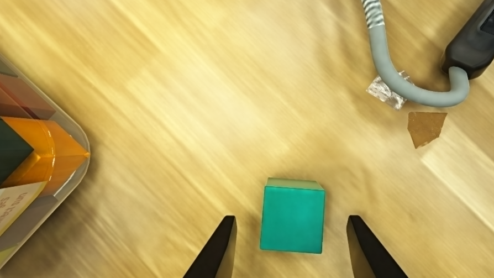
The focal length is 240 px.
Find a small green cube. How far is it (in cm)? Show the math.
Pixel: (297, 209)
Endpoints: (290, 251), (296, 179)
Size in the image = √((296 − 290)² + (251 − 179)²) = 72 px
Real size ≈ 3.1 cm
Depth = focal length × real size / size in the image = 240 × 3.1 / 72 = 10.3 cm
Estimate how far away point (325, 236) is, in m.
0.124
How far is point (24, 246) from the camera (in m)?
0.123
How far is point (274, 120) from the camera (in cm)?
12.9
